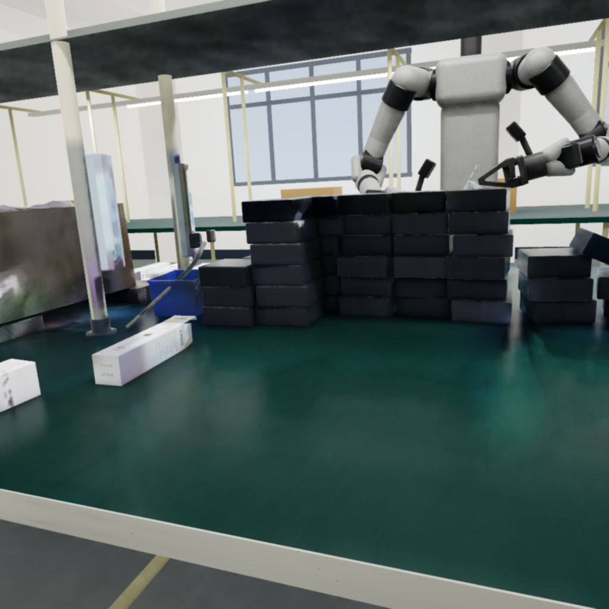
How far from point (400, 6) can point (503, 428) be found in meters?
0.607

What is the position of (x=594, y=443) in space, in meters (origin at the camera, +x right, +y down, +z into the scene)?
(0.267, 0.128, 0.479)

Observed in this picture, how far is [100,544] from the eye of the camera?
4.959 ft

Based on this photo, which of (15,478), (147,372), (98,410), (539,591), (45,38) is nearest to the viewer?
(539,591)

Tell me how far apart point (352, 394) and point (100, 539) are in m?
0.307

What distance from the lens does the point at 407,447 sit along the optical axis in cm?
48.9

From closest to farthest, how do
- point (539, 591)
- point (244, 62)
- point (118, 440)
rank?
point (539, 591) < point (118, 440) < point (244, 62)

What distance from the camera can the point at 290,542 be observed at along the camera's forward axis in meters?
0.367

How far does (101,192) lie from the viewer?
88.9cm

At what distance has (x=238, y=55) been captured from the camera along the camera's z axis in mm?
982

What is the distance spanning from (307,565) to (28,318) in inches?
32.15

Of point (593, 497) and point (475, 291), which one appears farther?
point (475, 291)

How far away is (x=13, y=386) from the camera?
63.3cm

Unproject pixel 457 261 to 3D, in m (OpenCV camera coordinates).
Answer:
(0.261, -0.072, 0.887)

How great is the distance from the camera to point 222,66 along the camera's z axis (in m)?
1.070

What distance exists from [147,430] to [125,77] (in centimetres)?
87.0

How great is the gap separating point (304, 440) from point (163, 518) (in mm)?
158

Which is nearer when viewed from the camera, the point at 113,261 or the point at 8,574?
the point at 113,261

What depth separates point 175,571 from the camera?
138.9cm

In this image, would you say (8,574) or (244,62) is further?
(8,574)

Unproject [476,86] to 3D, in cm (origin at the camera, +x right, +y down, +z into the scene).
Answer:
(49.8, -63.0, 150.5)

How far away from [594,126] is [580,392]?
43.86 inches

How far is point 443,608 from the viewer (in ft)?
1.083
